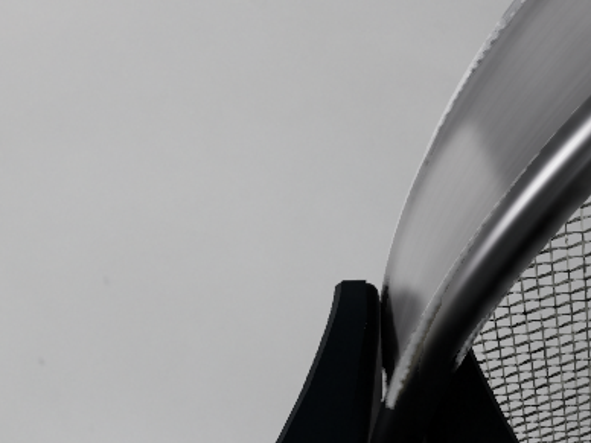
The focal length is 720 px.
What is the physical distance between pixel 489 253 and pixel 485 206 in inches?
0.59

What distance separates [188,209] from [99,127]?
0.067m

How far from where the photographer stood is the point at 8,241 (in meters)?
0.366

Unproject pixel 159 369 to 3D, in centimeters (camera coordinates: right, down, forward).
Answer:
(-6.1, 6.7, 33.3)

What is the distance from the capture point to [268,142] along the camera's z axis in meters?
0.377

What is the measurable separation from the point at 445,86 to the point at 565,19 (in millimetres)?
314

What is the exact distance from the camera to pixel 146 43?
0.408 m

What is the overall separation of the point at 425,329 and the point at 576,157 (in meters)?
0.023

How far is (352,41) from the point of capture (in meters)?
0.398

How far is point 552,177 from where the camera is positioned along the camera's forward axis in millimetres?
58

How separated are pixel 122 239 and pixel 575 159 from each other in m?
0.322

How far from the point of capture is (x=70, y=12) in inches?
16.56

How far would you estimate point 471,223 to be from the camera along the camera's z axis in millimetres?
79

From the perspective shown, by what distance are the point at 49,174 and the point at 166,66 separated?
0.083 metres

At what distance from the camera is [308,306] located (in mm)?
338

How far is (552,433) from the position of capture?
0.144 metres

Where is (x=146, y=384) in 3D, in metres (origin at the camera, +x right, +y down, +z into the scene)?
(-0.066, 0.074, 0.330)

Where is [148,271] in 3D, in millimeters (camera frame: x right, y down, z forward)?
(-69, 24, 353)
